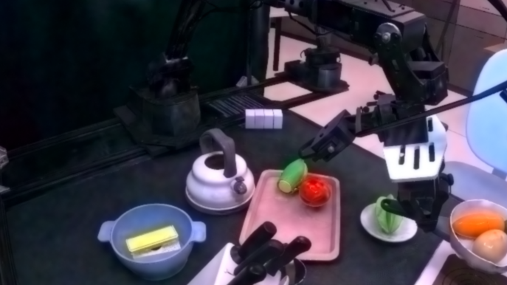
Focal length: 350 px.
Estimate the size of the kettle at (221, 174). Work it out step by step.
Physical span ≈ 11.2 cm
Endpoints: (192, 164), (254, 185)
Span in the image = sqrt((254 - 192)^2 + (185 - 164)^2) = 65 px
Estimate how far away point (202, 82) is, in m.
1.00
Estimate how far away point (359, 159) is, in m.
0.76
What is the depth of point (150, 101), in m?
0.68
